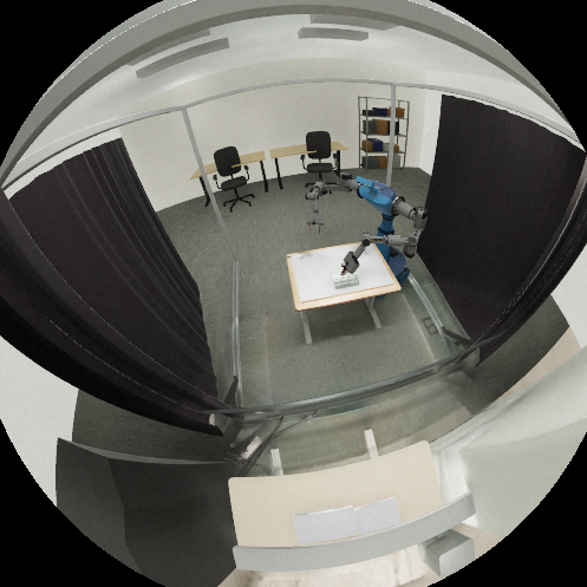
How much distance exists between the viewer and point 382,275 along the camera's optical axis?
158.2 centimetres

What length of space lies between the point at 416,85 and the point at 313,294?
1.993 m

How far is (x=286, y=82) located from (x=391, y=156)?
1335 mm

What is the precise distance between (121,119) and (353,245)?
6.116 ft

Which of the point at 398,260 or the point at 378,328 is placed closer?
the point at 378,328

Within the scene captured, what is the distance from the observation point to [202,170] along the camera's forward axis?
183.0 cm

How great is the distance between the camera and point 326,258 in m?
1.773

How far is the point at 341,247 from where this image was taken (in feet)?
6.024

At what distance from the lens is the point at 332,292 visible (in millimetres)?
1544

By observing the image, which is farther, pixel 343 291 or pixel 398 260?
pixel 398 260

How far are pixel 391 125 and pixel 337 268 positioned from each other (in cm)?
166.0

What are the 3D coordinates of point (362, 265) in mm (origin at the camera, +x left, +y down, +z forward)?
(-538, -223, 1676)

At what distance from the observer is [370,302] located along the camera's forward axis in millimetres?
2060

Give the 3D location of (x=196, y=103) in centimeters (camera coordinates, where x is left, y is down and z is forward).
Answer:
(85.6, -166.3, 130.3)

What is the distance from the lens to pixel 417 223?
1299 millimetres

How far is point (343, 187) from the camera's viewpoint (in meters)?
1.805

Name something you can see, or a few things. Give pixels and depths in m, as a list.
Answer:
- clear divided box [339,280]: 1.538 m
